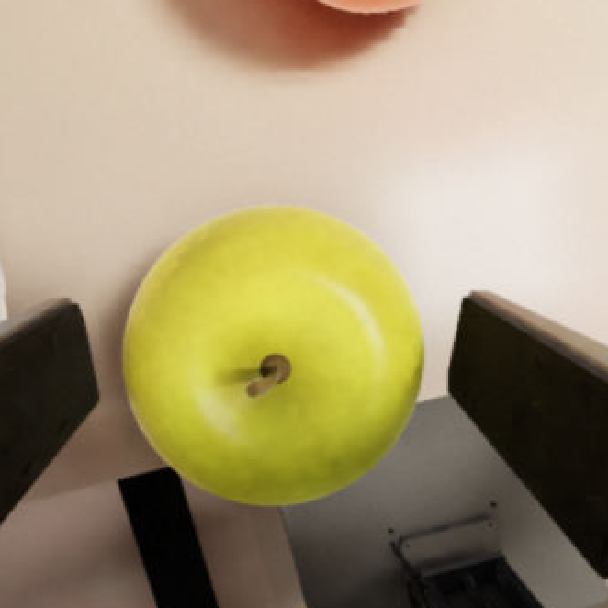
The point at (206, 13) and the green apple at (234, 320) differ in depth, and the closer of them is the green apple at (234, 320).
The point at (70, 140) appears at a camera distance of 10.7 cm.
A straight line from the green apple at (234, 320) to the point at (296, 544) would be 68.7 cm long.
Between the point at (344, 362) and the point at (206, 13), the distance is 11.3 cm.
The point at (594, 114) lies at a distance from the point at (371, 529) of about 67.4 cm.
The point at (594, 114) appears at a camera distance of 11.9 cm.
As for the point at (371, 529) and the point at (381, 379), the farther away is the point at (371, 529).
